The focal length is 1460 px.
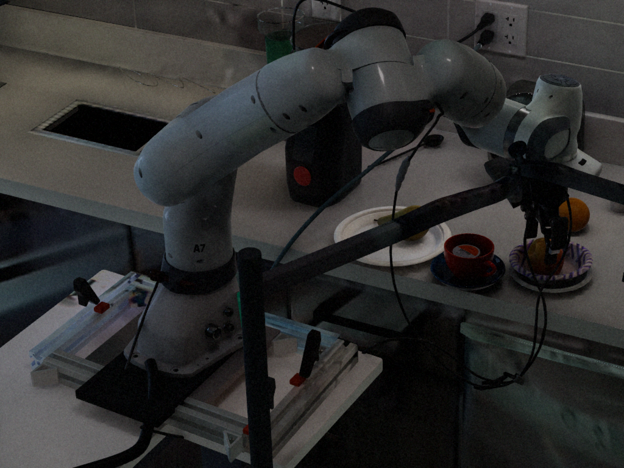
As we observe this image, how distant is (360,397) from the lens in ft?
9.497

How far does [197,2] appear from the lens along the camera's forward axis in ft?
11.069

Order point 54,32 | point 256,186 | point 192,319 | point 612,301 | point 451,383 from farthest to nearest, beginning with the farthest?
point 54,32 > point 256,186 > point 451,383 > point 612,301 > point 192,319

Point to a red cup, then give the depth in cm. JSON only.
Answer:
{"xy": [468, 269], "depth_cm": 261.9}

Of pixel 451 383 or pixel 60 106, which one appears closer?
pixel 451 383

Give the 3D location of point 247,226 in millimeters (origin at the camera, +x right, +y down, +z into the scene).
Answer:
(-126, -15, 2866)

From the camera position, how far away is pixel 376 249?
2.060 metres

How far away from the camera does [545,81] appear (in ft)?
8.068

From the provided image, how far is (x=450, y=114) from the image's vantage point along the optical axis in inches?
86.93

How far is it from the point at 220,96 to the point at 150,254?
84.6 cm

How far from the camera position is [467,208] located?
84.36 inches

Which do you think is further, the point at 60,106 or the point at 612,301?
the point at 60,106

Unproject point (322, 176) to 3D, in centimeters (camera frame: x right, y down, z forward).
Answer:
(2.1, -11.4, 287.5)

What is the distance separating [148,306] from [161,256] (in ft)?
1.976

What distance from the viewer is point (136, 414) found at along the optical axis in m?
2.255

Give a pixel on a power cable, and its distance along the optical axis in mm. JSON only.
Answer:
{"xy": [281, 256], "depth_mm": 2780}

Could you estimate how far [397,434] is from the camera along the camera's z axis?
2893mm

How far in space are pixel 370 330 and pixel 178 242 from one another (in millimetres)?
564

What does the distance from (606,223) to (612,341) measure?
0.364 meters
